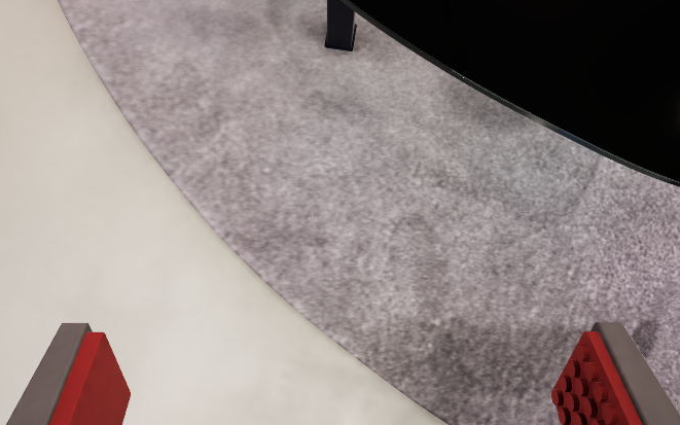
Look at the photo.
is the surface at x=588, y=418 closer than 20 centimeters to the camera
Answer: Yes
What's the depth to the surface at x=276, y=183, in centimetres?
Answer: 97 centimeters
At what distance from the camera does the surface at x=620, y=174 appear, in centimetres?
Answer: 98 centimeters
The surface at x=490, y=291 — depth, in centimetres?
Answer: 95 centimeters
